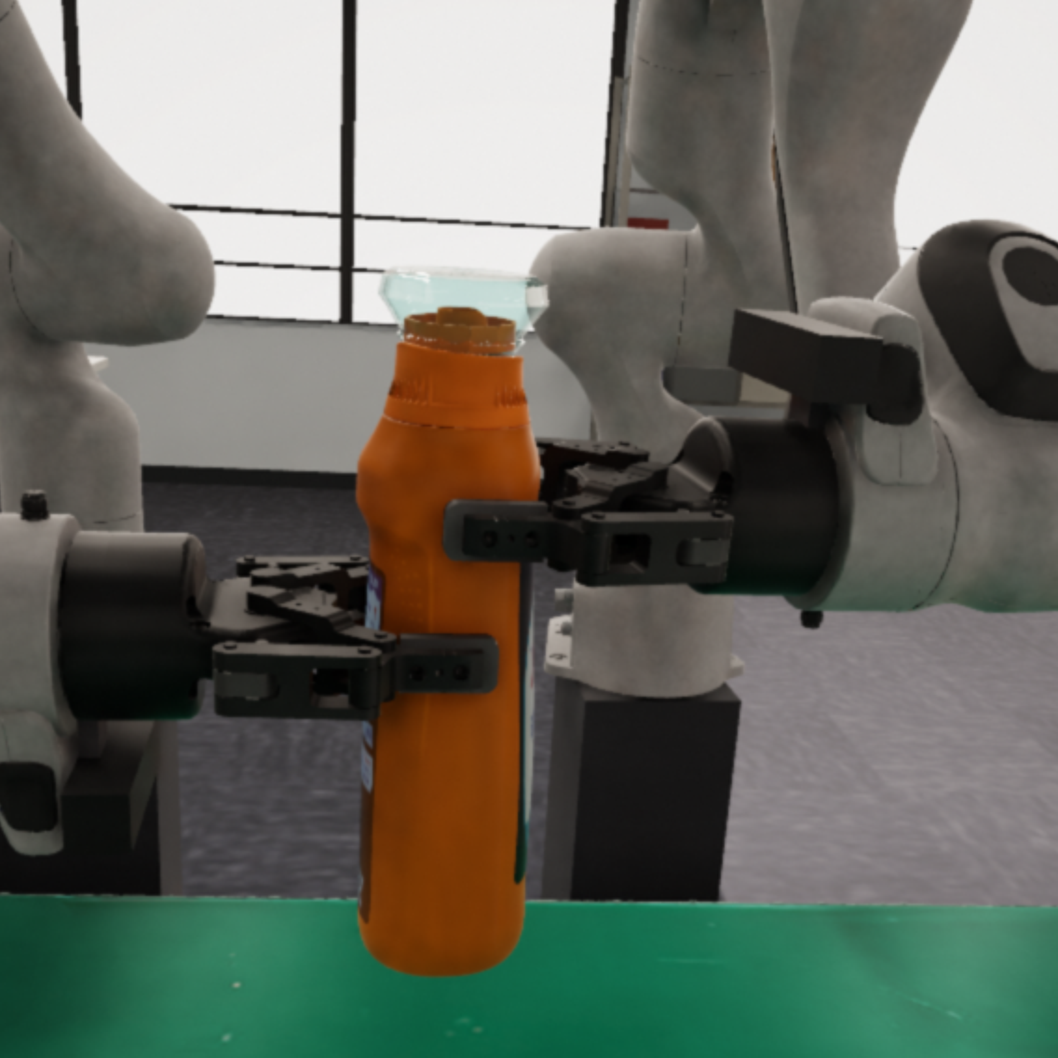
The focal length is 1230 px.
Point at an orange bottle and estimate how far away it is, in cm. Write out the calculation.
Pixel: (444, 850)
Endpoints: (436, 977), (451, 352)
Apparent size = sqrt((451 - 436)^2 + (977 - 352)^2) = 625 px
Physical size: about 25.7 cm
Distance = focal length * physical size / apparent size = 1230 * 25.7 / 625 = 50.6 cm
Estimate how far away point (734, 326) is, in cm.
53.9
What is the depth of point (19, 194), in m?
0.856
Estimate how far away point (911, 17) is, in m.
0.620
